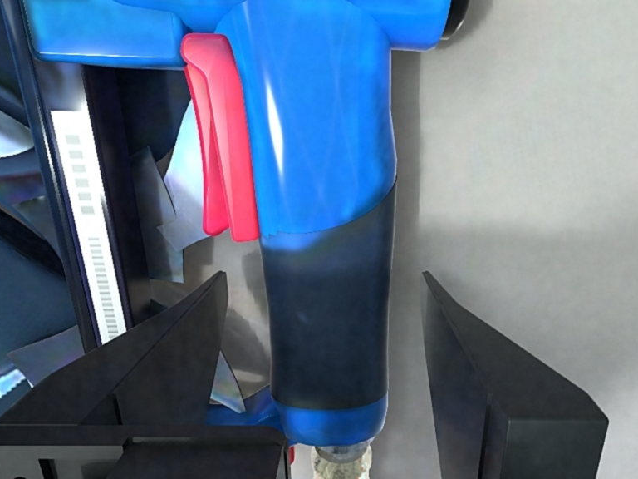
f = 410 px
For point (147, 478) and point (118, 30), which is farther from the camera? Point (118, 30)
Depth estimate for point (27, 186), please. ~15.9 cm
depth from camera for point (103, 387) ~9.4 cm
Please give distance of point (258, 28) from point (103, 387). ~9.5 cm
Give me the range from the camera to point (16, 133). ~14.7 cm
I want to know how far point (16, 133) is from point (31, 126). ~2.8 cm
